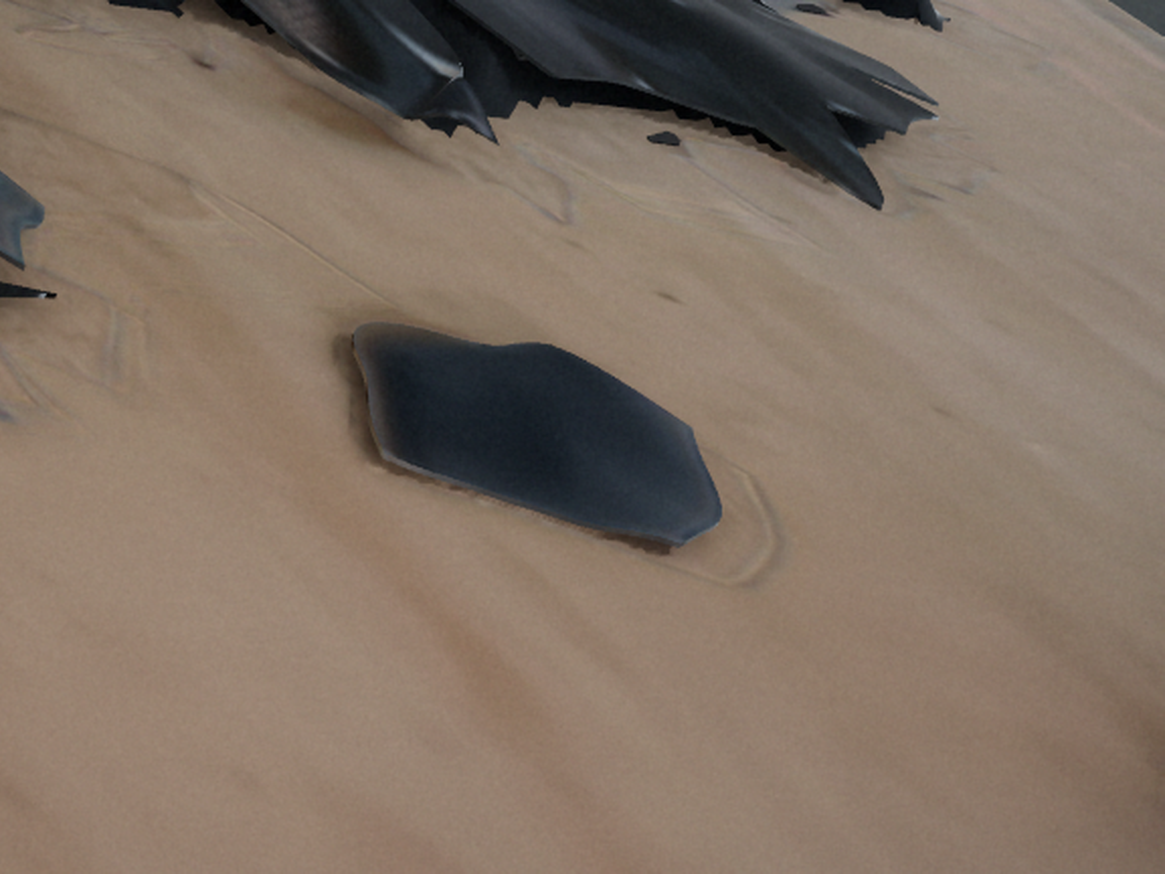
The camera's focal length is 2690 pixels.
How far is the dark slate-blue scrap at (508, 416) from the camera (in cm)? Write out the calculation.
True size ≈ 8.3 cm
Edges: (360, 367), (715, 485)
Size in the image = √((715 - 360)² + (485 - 367)²) = 374 px
Distance = focal length · true size / size in the image = 2690 · 8.3 / 374 = 59.7 cm
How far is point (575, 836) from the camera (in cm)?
46.1
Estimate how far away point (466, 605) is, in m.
0.516
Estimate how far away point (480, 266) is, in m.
0.664
